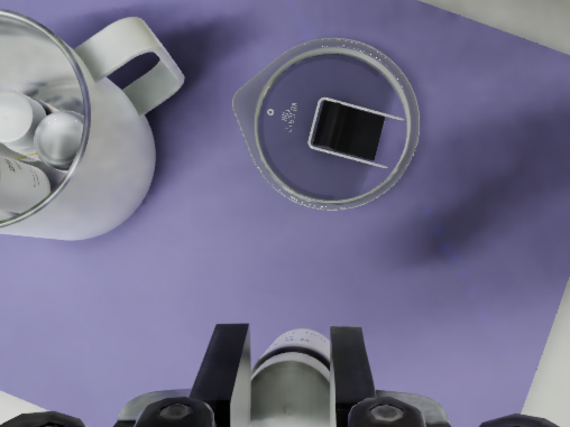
The bottle seen at (10, 179) is at a depth of 0.311 meters.
The camera depth at the point at (515, 36) is 0.356 meters.
Seen from the camera, the point at (167, 157) lies at a depth of 0.364 meters.
The estimated depth of the point at (458, 323) from the camera is 0.348 meters.
Going straight from the bottle seen at (10, 179) to the point at (28, 159) covers 0.043 meters.
The Euclidean distance from the point at (515, 36) to the point at (274, 232) measures 0.158 meters.
